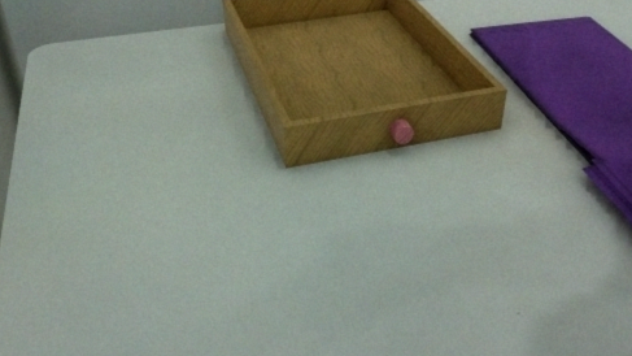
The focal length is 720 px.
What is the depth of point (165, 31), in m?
0.86
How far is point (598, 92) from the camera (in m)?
0.72
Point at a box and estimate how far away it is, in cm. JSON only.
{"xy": [326, 40], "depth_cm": 82.7}
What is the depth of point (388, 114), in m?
0.63
